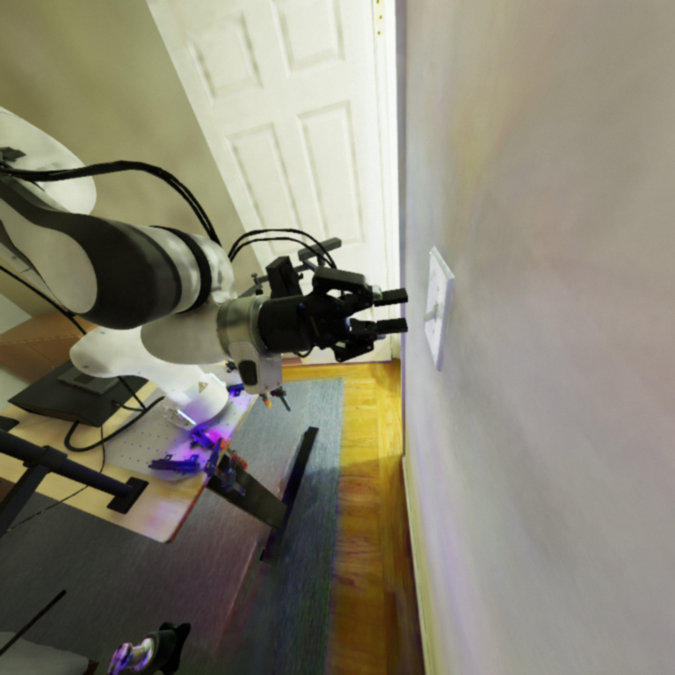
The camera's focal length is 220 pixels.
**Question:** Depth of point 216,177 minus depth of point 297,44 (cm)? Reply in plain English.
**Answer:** My estimate is 43.1 cm.

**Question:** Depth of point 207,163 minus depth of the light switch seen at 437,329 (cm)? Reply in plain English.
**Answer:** My estimate is 98.1 cm.

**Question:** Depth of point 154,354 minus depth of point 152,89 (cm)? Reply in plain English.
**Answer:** My estimate is -76.1 cm.

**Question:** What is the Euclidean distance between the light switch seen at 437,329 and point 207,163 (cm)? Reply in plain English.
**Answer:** 160.3 cm

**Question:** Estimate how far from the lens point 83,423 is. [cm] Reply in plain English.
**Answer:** Its depth is about 83.8 cm.

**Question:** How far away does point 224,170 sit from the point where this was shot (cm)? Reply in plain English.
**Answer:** Its depth is about 114.7 cm.

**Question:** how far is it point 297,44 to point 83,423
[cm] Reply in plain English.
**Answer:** Estimated: 164.3 cm.

